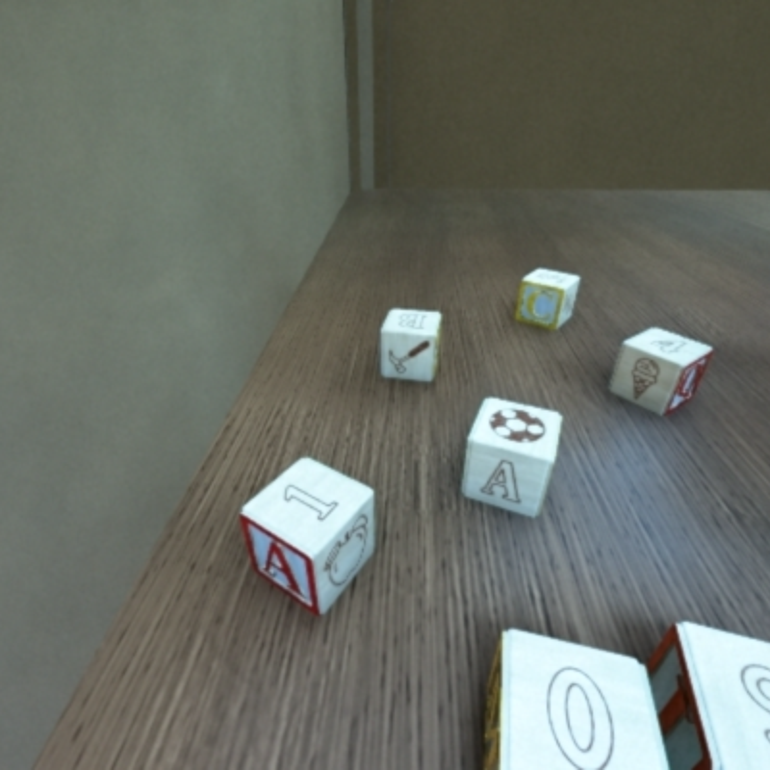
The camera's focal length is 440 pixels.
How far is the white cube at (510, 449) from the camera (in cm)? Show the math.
Physical size ~ 4.0 cm
Edges: (498, 506), (521, 404)
Size in pixels = sqrt((521 - 498)**2 + (506 - 404)**2) = 105 px
Distance = focal length * physical size / size in pixels = 440 * 4.0 / 105 = 16.8 cm
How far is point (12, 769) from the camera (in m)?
0.099
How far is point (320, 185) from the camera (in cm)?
47.7
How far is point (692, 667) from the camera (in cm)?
9.5
